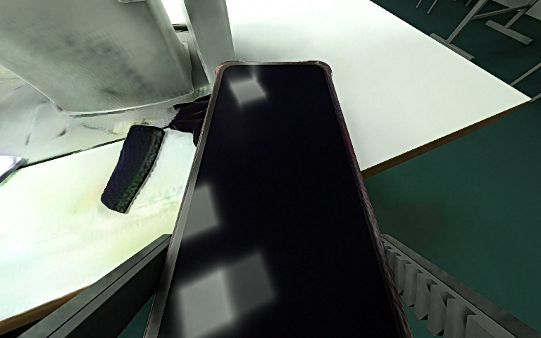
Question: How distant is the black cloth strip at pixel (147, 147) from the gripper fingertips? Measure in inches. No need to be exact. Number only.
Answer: 5

